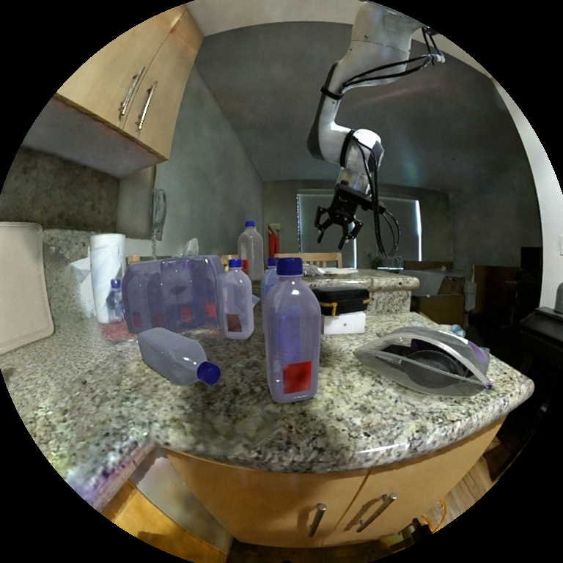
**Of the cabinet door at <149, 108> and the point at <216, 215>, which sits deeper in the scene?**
The point at <216, 215>

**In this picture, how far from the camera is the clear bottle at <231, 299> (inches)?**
16.9 inches

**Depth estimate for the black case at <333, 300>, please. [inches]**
17.2 inches

